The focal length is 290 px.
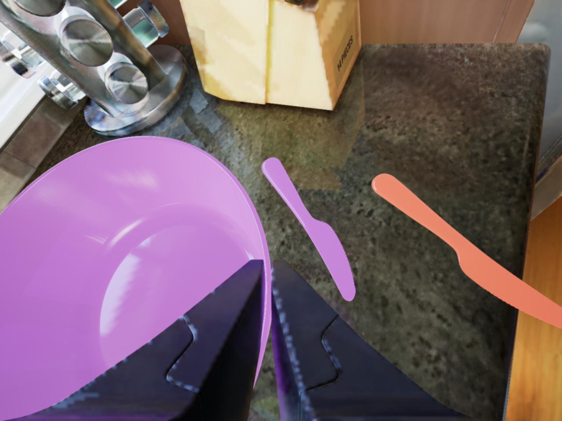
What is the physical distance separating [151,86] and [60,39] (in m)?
0.126

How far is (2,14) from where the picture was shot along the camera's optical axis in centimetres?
28.7

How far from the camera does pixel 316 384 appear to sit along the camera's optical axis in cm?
3.5

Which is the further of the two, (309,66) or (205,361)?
(309,66)

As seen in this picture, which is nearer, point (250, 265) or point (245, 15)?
point (250, 265)

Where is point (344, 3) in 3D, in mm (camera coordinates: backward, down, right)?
(-275, -199, 61)

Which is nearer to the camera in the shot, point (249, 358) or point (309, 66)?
point (249, 358)

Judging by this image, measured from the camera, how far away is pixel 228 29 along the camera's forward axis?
0.275 metres

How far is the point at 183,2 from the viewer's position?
26.8 cm

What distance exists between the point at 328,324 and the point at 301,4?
26.1cm

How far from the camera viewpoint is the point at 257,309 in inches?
2.66

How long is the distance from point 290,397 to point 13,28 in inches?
17.23

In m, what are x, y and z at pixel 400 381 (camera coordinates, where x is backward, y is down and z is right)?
(-0.036, 0.021, 0.015)

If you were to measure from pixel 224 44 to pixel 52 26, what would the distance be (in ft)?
0.636

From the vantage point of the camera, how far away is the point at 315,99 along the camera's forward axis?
0.319m

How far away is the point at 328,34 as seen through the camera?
0.856 ft

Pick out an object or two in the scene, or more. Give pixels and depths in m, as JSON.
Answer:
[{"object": "purple knife", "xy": [315, 232], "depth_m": 0.271}, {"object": "orange knife", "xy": [483, 264], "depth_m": 0.220}]

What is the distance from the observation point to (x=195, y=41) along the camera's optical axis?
0.308 meters
